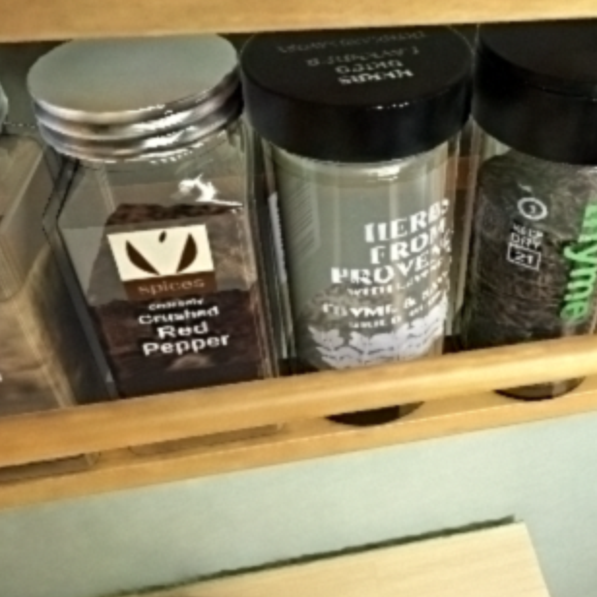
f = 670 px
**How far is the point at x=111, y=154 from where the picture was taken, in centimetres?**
13.0

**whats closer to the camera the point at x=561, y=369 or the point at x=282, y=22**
point at x=282, y=22

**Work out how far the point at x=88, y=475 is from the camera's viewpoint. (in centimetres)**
19.9

